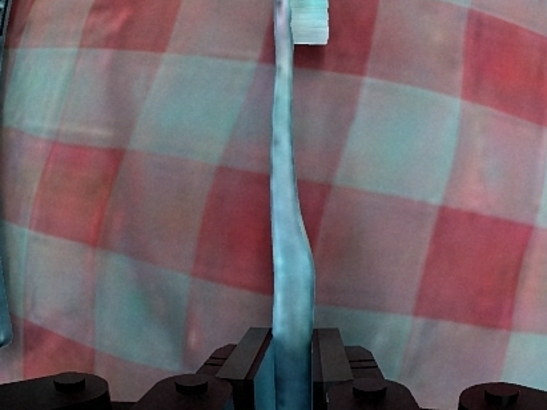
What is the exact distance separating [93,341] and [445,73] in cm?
13.1

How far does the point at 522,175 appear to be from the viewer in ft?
0.312

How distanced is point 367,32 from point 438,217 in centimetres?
5.6

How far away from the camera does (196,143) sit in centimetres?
10.6

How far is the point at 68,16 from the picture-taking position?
114mm

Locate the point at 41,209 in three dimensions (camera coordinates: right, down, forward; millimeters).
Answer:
(-75, 1, 111)

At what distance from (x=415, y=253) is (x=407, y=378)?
0.116 feet

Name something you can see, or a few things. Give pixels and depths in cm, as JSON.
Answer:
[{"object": "light blue toothbrush", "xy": [293, 325], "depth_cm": 8.3}]

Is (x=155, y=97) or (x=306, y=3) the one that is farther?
(x=155, y=97)

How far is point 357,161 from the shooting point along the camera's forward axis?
101mm

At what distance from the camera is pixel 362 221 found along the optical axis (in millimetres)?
100

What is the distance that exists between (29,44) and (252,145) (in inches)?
3.71

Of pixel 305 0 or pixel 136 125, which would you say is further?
pixel 136 125

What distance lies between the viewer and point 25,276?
0.111 m

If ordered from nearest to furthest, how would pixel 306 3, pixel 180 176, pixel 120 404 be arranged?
pixel 120 404 → pixel 306 3 → pixel 180 176

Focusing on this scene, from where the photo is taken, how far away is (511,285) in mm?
94

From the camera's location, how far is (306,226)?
10.1 cm

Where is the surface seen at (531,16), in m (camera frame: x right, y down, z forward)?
(0.082, -0.062, 0.096)
